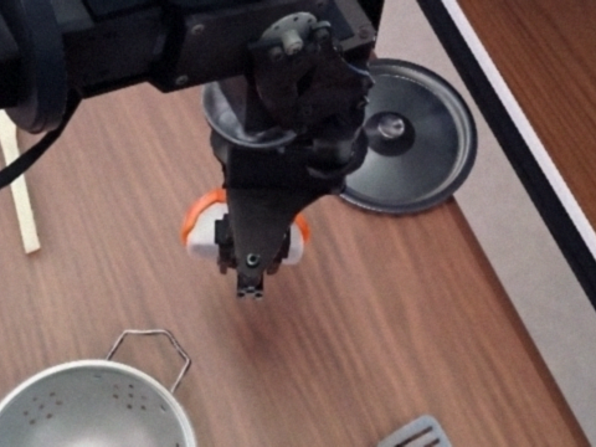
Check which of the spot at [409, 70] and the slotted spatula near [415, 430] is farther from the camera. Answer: The spot at [409, 70].
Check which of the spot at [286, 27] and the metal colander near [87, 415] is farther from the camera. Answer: The metal colander near [87, 415].
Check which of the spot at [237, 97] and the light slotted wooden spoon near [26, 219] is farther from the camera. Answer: The light slotted wooden spoon near [26, 219].
